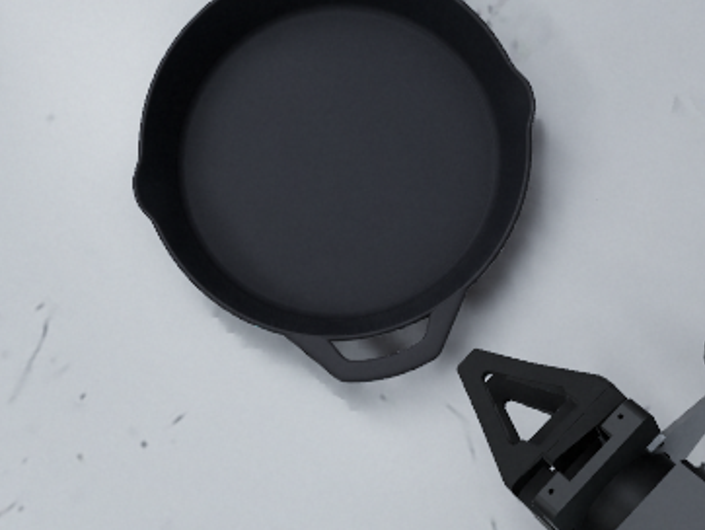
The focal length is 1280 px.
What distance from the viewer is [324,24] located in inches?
30.76

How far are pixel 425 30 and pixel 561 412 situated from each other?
0.283 metres

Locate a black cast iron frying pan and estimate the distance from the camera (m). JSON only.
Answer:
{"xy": [333, 195], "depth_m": 0.759}

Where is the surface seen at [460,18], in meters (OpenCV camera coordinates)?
(0.062, -0.141, 0.750)

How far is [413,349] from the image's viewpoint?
705mm

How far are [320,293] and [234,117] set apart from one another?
0.385 ft

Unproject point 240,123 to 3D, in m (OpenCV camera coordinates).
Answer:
(-0.066, -0.083, 0.772)

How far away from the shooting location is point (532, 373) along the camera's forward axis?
0.606 meters

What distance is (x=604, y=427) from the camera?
1.827 feet

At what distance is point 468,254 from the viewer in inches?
29.29

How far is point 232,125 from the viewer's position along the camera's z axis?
2.534ft

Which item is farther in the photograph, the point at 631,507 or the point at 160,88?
the point at 160,88

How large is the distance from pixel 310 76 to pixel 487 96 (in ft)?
0.346

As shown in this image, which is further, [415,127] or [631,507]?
[415,127]

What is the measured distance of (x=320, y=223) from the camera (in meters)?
0.757

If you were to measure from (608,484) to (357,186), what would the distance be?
26.5 cm

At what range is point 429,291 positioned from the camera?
29.16 inches
